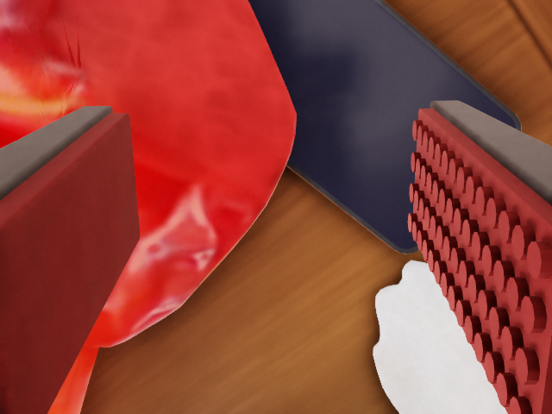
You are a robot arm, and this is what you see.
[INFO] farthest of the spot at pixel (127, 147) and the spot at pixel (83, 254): The spot at pixel (127, 147)
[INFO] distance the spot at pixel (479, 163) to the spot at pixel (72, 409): 22.9 cm
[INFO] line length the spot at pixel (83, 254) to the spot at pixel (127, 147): 2.8 cm
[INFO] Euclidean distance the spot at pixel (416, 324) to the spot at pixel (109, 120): 20.5 cm
